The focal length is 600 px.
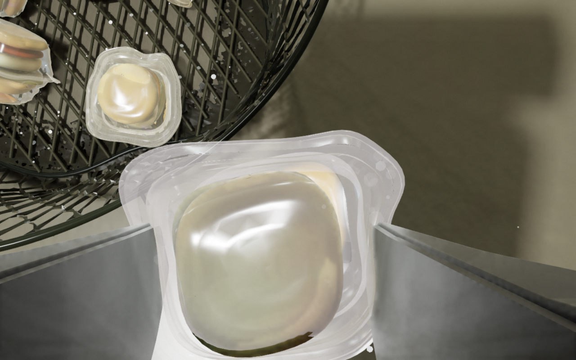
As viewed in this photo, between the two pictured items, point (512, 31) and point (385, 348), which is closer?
point (385, 348)

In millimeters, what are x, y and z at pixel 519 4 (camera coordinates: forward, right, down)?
(276, 106, -80)

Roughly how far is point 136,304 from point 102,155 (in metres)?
0.19

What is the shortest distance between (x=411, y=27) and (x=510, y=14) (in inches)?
1.80

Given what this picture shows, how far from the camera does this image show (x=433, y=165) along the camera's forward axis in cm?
26.9

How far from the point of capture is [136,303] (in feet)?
0.28

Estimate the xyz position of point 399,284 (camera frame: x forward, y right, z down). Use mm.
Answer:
(75, 14, 13)

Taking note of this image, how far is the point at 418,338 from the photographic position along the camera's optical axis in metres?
0.07

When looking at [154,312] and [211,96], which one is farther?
[211,96]

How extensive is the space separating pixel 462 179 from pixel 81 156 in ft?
0.55

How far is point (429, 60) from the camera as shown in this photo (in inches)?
10.76

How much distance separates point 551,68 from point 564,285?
0.26 metres

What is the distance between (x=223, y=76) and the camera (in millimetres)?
265

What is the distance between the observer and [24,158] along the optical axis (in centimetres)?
26.6

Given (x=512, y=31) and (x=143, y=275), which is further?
(x=512, y=31)

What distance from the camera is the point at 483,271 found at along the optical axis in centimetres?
5.0

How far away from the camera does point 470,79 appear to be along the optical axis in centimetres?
27.2
